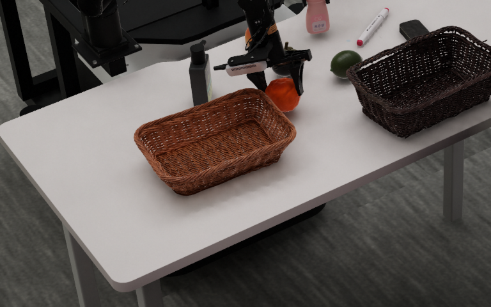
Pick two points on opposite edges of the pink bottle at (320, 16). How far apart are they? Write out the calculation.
Physical size ≈ 5.4 cm
Opposite edges: (305, 16), (329, 16)
Size in pixels = 329 − 305 = 24 px
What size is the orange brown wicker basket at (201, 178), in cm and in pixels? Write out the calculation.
Physical size ≈ 29.9 cm
Opposite edges: (150, 166), (284, 115)
Size in pixels = √((284 − 150)² + (166 − 115)²) = 143 px
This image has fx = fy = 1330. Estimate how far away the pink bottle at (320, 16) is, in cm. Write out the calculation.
Depth = focal length × physical size ÷ size in pixels = 1330 × 5.4 ÷ 24 = 299.3 cm
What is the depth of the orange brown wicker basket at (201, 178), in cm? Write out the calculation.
Depth = focal length × physical size ÷ size in pixels = 1330 × 29.9 ÷ 143 = 278.1 cm
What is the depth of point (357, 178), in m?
2.64
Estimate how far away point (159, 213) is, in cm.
260.4
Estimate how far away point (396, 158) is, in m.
2.68
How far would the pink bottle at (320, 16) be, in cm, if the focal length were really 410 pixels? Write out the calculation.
Depth = focal length × physical size ÷ size in pixels = 410 × 5.4 ÷ 24 = 92.2 cm
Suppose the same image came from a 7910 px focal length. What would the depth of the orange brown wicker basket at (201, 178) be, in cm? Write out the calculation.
Depth = focal length × physical size ÷ size in pixels = 7910 × 29.9 ÷ 143 = 1653.9 cm
